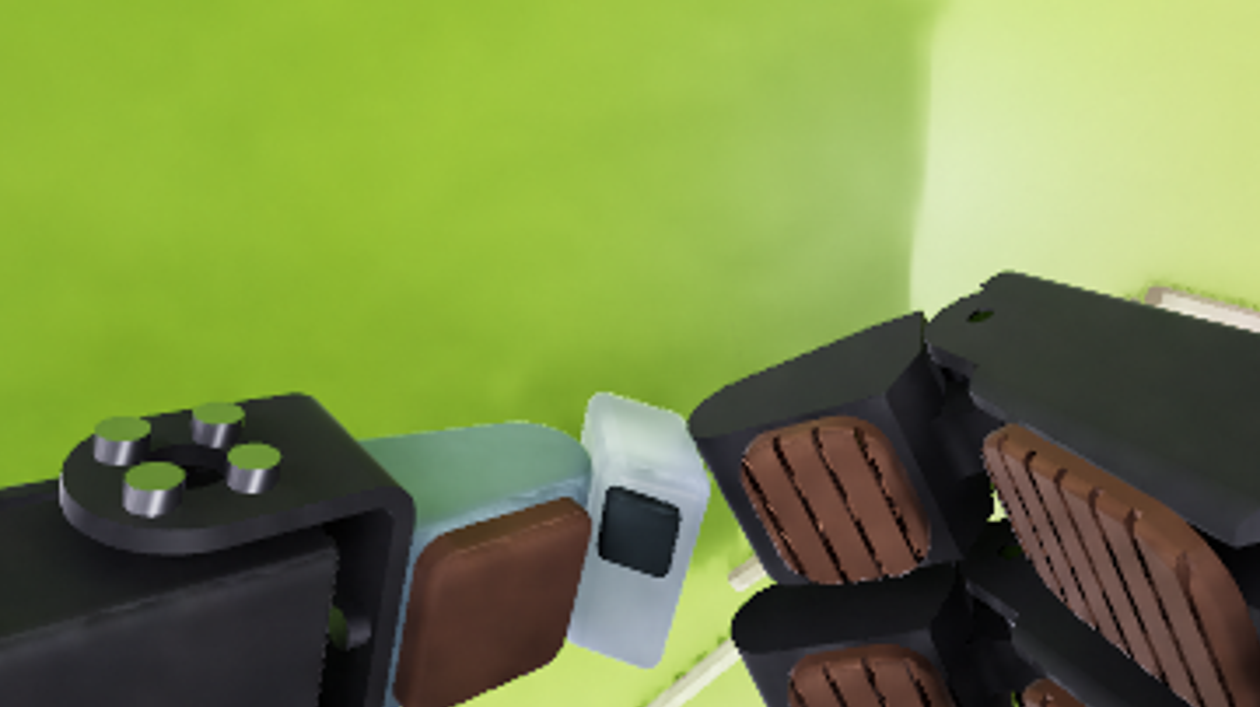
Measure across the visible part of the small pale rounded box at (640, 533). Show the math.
True size: about 2.8 cm
Endpoints: (631, 664), (649, 406)
Apparent size = sqrt((649 - 631)^2 + (664 - 406)^2) = 259 px
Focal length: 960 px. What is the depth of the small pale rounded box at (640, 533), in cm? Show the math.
Depth = focal length * true size / apparent size = 960 * 2.8 / 259 = 10.4 cm
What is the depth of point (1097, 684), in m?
0.08
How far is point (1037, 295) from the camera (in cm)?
8.8
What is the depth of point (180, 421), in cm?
7.8
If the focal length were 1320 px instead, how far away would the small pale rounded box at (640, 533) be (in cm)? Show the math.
Depth = focal length * true size / apparent size = 1320 * 2.8 / 259 = 14.3 cm
